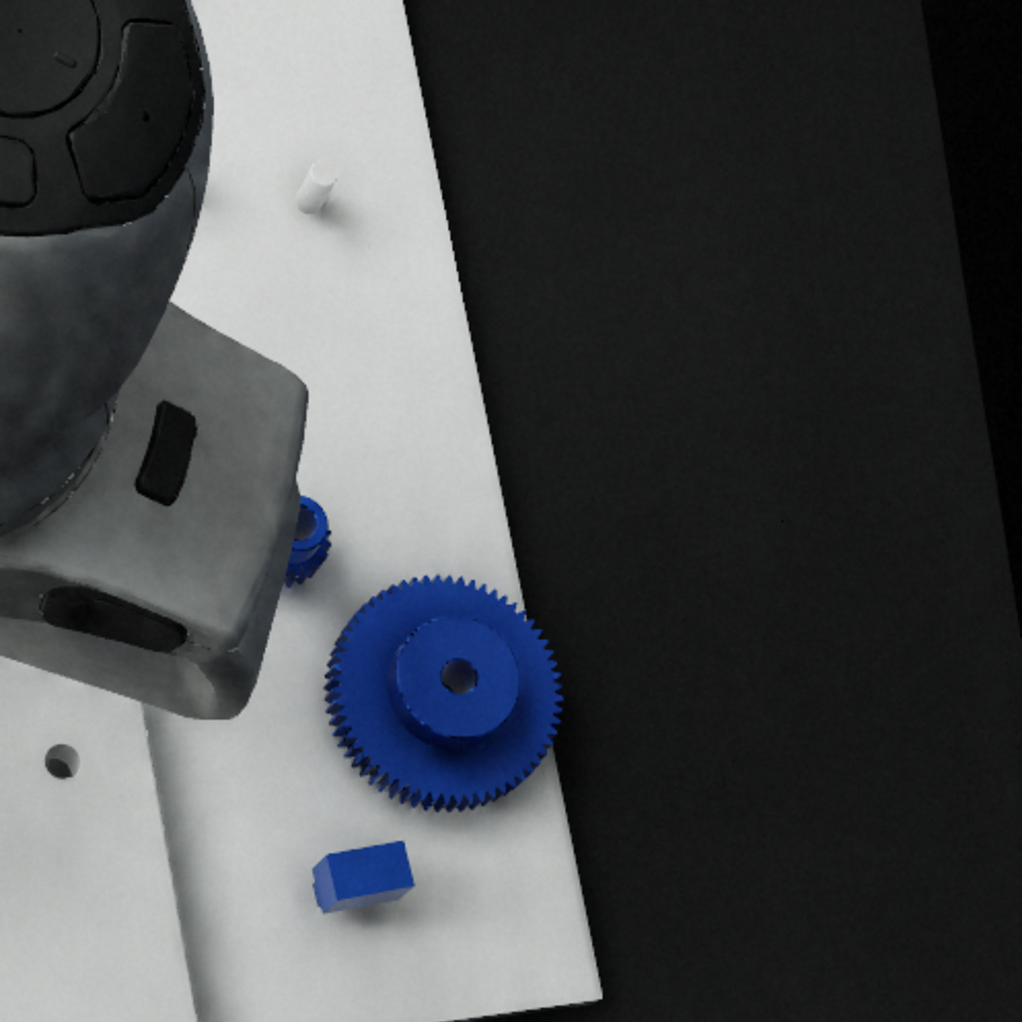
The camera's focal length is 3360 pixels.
Q1. For a 5 cm opening, is the large blue toothed disc @ column 467, row 652 narrow enough?
A1. no

